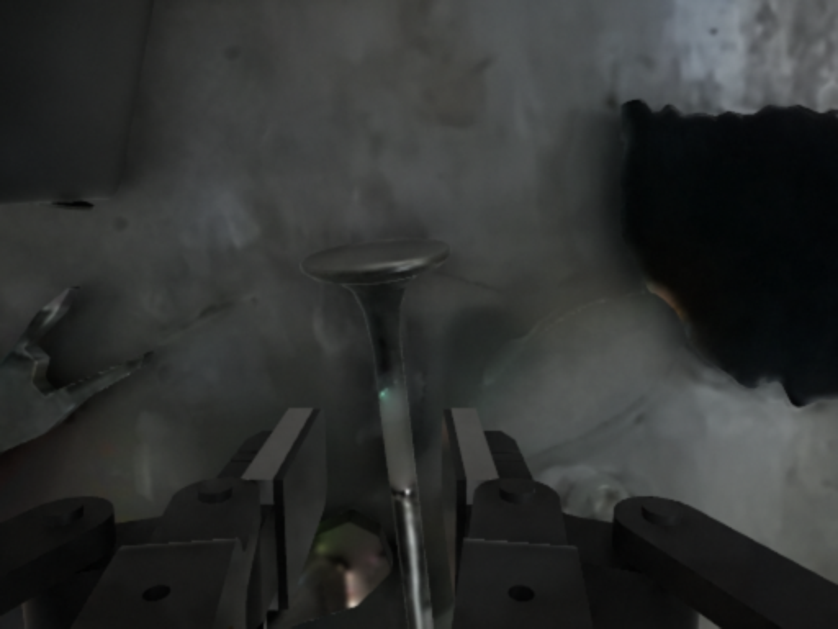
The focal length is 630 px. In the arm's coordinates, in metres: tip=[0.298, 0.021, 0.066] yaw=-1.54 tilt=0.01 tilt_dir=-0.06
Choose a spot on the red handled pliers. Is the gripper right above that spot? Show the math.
Red handled pliers: at (28, 398)
Where the gripper would land: (391, 397)
Gap right in the image ≈ -0.106 m
Gap up in the image ≈ -0.004 m
Image right, in the arm's axes = (cos(yaw), sin(yaw)) = (cos(-1.54), sin(-1.54)) = (0.031, -1.000)
Image up, in the arm's axes = (-sin(yaw), cos(yaw)) = (1.000, 0.031)
Move = gap right × image right + gap up × image up = -0.106 × (0.031, -1.000) + (-0.004) × (1.000, 0.031) = (-0.007, 0.106) m
Goal = tip + move = (0.298, 0.021) + (-0.007, 0.106) = (0.291, 0.127) m
Distance to move = √((-0.007)² + 0.106²) = 0.106 m
Lined up (within 0.02 m)? 0.106 ≥ 0.02, so no
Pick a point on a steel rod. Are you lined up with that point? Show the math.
Steel rod: at (382, 287)
Where the gripper would land: (391, 397)
Gap right in the image ≈ -0.001 m
Gap up in the image ≈ 0.031 m
Image right, in the arm's axes = (cos(yaw), sin(yaw)) = (cos(-1.54), sin(-1.54)) = (0.031, -1.000)
Image up, in the arm's axes = (-sin(yaw), cos(yaw)) = (1.000, 0.031)
Move = gap right × image right + gap up × image up = -0.001 × (0.031, -1.000) + 0.031 × (1.000, 0.031) = (0.031, 0.002) m
Goal = tip + move = (0.298, 0.021) + (0.031, 0.002) = (0.329, 0.023) m
Distance to move = √(0.031² + 0.002²) = 0.031 m
Lined up (within 0.02 m)? 0.031 ≥ 0.02, so no
